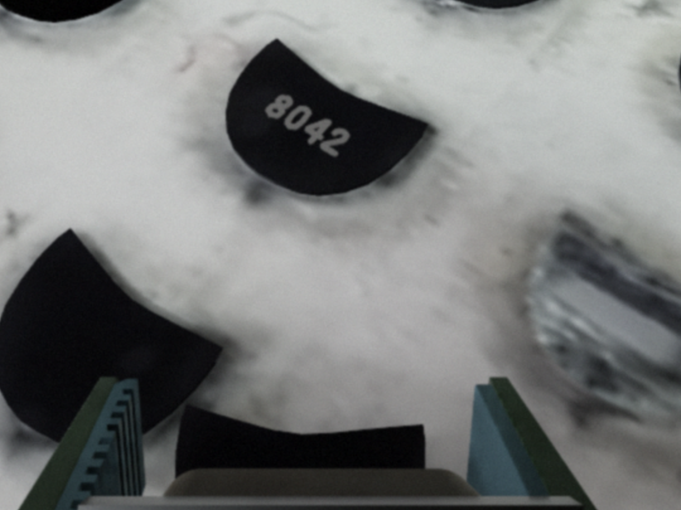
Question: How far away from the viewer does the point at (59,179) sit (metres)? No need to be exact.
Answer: Its depth is about 0.19 metres.

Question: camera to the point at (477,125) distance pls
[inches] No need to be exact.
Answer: Somewhere near 8 inches.

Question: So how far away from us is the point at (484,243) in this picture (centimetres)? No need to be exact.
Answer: It's about 19 centimetres away.

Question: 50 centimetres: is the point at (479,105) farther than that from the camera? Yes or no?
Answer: no

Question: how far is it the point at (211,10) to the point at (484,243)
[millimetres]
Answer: I get 110 millimetres.

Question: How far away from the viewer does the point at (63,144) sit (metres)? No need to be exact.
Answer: Its depth is about 0.19 metres.

